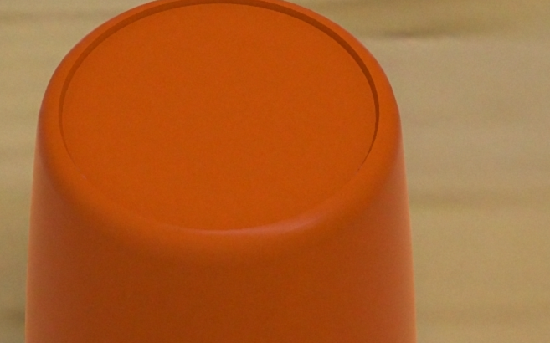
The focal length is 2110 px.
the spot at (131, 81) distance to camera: 0.32 m
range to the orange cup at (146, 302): 0.30 m
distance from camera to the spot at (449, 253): 0.41 m
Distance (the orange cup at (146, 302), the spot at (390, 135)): 0.04 m
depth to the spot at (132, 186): 0.30 m
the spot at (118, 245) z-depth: 0.30 m
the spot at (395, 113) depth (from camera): 0.31 m
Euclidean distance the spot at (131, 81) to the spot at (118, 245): 0.03 m
